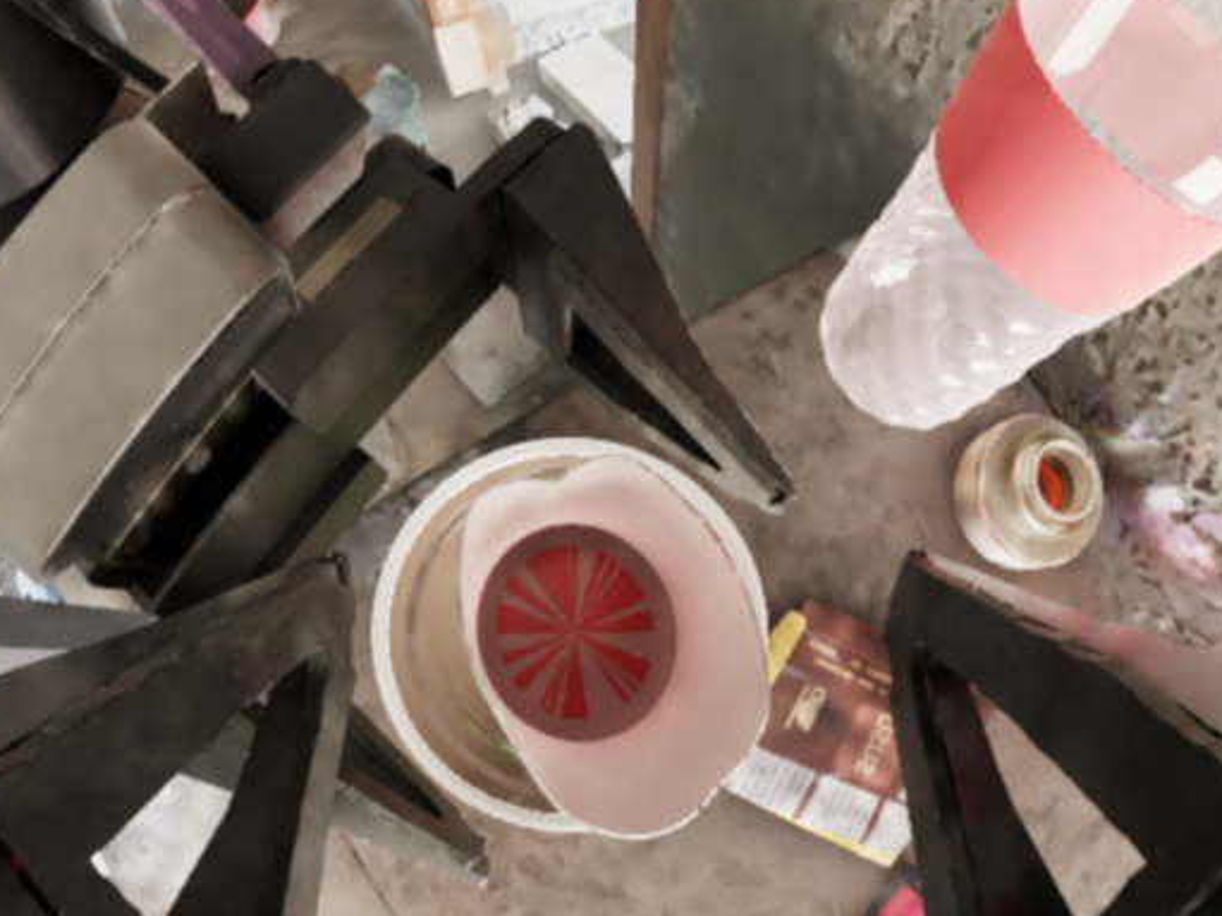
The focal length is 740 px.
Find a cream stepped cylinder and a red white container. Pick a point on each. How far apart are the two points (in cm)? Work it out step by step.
Cream stepped cylinder: pixel (1010, 448), depth ≈ 23.0 cm
Red white container: pixel (661, 656), depth ≈ 17.3 cm
Difference in the image plane ≈ 13.4 cm
Depth difference = 23.0 - 17.3 = 5.7 cm
Distance = √(difference in the image plane² + depth difference²) = √(13.4² + 5.7²) = 14.6 cm
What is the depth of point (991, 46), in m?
0.112
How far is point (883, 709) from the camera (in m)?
0.228
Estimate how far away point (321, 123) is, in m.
0.067
